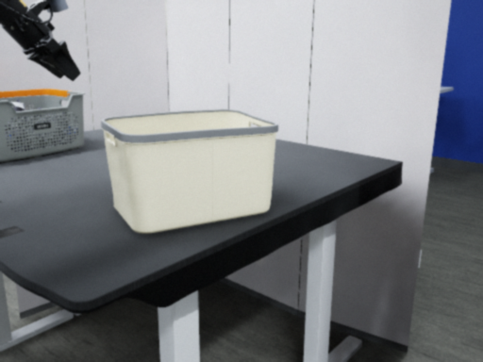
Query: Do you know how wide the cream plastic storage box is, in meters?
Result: 0.35 m
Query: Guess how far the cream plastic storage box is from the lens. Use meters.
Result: 0.98 m
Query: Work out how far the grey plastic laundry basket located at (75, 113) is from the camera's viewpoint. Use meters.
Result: 1.68 m
